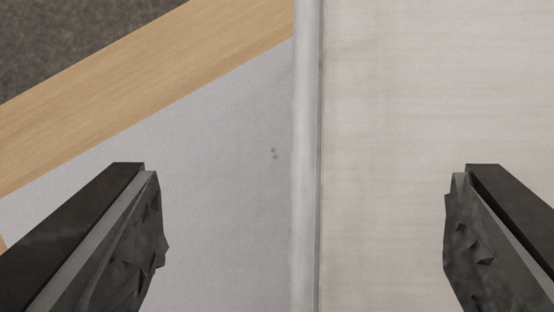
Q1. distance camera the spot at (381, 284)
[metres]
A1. Roughly 0.137 m.

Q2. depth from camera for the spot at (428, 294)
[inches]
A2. Roughly 5.4 in.

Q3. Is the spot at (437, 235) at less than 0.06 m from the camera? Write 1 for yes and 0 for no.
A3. 0

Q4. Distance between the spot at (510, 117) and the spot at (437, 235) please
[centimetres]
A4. Roughly 3.7 cm.

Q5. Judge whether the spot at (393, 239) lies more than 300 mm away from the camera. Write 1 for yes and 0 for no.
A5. 0

